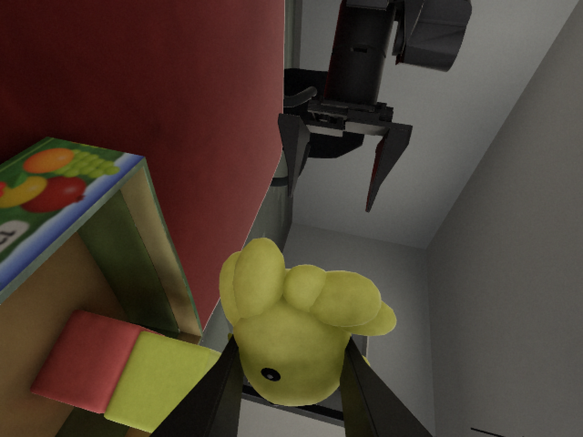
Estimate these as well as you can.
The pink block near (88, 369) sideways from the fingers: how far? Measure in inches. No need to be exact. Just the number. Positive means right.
-6
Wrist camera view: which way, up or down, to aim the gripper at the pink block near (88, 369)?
down
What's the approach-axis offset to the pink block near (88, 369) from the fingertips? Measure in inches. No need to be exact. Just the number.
2
